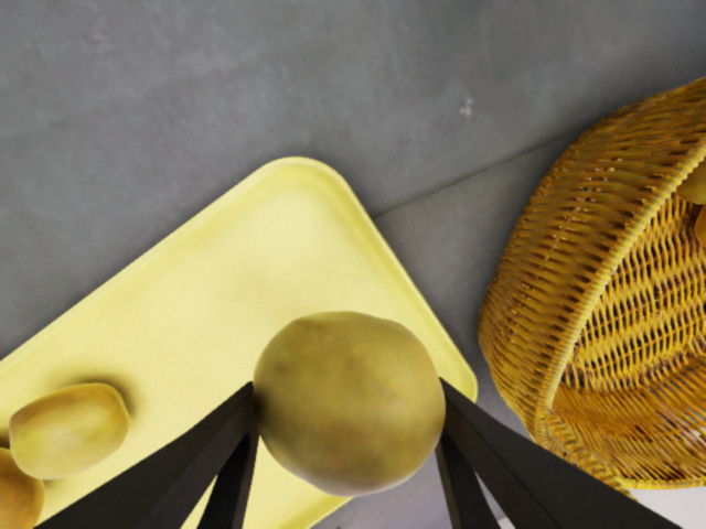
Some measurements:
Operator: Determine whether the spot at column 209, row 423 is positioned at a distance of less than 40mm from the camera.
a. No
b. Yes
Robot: a
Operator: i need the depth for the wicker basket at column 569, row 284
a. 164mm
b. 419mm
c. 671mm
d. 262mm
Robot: a
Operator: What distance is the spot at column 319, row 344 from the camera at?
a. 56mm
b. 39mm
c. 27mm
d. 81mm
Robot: d
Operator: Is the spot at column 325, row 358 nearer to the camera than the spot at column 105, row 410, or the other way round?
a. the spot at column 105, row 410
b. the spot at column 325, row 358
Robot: b
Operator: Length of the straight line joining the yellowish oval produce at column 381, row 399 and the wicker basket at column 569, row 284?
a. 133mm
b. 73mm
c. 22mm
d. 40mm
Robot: a
